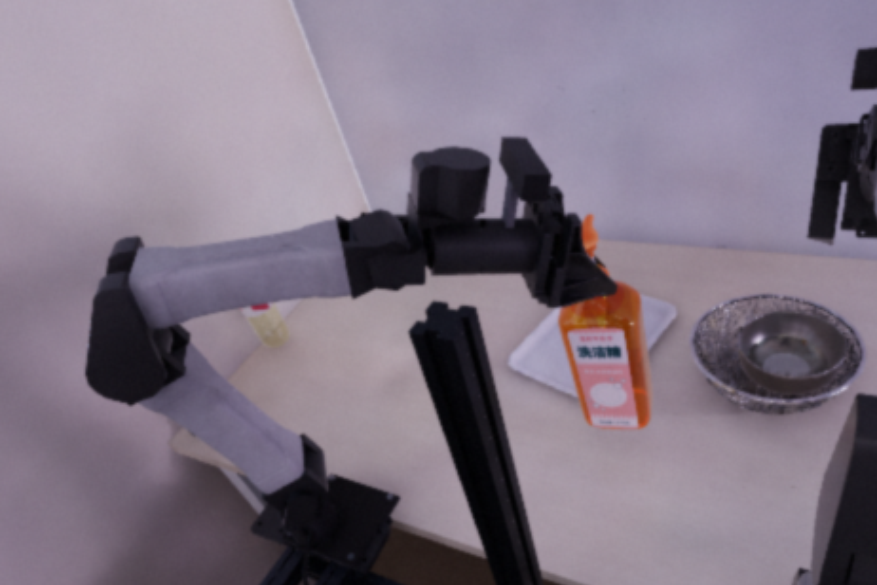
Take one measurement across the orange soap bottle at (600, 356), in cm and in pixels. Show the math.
True size ≈ 9.1 cm
Edge pixels: (569, 361), (647, 351)
Size in the image = sqrt((647 - 569)^2 + (361 - 351)^2) = 79 px
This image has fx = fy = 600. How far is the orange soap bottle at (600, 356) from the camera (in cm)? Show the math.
Depth = focal length * true size / size in the image = 600 * 9.1 / 79 = 69.1 cm
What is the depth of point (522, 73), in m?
1.048
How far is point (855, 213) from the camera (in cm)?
52.1
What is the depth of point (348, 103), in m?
1.253
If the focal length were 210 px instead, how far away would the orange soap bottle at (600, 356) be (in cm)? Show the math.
Depth = focal length * true size / size in the image = 210 * 9.1 / 79 = 24.2 cm
